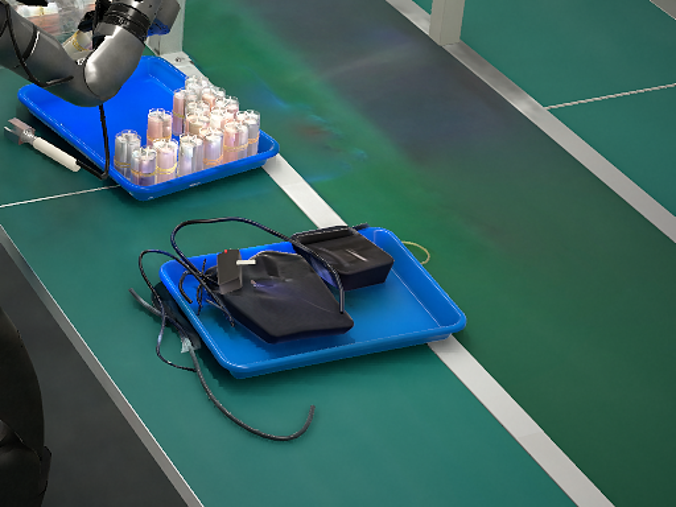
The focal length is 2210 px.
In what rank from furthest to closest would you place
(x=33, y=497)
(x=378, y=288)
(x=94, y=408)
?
(x=94, y=408), (x=33, y=497), (x=378, y=288)

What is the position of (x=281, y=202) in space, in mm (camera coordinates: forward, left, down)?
(3063, 78, -70)

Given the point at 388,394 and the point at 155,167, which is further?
the point at 155,167

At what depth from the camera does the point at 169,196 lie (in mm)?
3050

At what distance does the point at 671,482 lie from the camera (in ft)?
8.55

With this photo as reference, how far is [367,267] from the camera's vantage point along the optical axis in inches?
112.58

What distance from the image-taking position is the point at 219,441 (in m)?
2.59

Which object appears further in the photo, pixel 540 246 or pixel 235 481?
pixel 540 246

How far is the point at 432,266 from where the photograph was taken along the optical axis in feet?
9.71

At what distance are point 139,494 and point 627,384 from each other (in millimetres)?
1160

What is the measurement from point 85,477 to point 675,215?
1142mm

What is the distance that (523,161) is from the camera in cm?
322.7

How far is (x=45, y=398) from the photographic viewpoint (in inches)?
152.38

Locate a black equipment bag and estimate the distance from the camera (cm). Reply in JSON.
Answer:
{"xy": [255, 295], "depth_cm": 279.0}

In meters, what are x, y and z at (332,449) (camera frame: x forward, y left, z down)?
(2.597, 0.007, 0.230)

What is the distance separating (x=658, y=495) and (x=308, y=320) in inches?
19.20

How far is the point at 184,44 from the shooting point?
11.295 ft

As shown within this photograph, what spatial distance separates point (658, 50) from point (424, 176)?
0.61 metres
